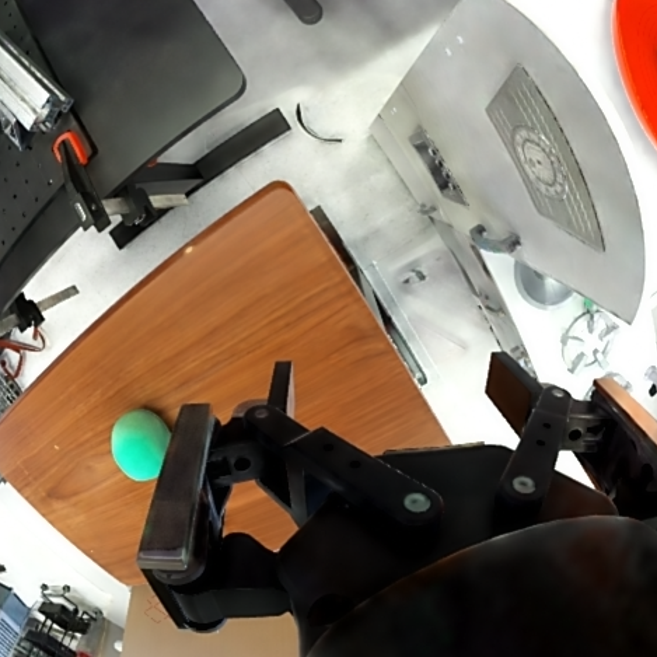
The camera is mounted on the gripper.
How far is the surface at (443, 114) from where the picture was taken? 13.7 inches
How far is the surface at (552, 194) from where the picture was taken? 9.4 inches
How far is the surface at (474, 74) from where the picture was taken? 9.2 inches
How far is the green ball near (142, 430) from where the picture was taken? 12.4 inches
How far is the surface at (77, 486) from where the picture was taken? 16.0 inches
